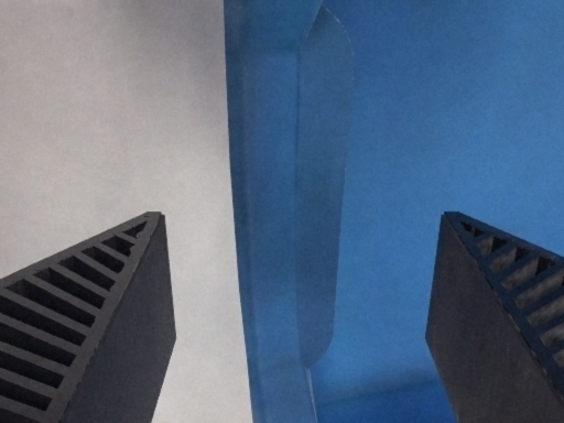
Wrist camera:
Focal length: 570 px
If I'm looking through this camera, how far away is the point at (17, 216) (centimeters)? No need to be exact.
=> 16 centimeters, roughly.
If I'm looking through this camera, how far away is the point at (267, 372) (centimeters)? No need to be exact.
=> 12 centimeters, roughly.
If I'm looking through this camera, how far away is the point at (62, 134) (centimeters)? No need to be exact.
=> 15 centimeters, roughly.
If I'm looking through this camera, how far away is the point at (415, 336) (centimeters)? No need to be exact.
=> 23 centimeters, roughly.
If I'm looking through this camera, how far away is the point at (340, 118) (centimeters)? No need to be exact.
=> 9 centimeters, roughly.
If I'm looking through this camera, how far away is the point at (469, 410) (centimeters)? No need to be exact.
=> 8 centimeters, roughly.
